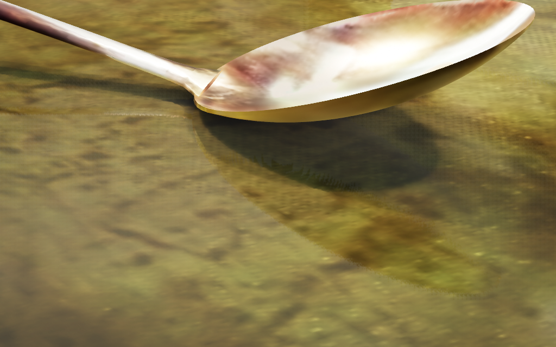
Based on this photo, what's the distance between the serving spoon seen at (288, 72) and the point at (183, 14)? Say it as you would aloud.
sixty-three millimetres
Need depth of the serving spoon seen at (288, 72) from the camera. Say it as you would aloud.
six hundred twenty-six millimetres
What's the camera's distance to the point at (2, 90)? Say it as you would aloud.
six hundred ten millimetres
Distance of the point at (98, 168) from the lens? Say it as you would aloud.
five hundred sixty-eight millimetres
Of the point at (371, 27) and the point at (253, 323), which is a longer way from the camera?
the point at (371, 27)
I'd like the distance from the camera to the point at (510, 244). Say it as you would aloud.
five hundred forty-five millimetres
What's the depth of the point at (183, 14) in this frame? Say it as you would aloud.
six hundred seventy-seven millimetres
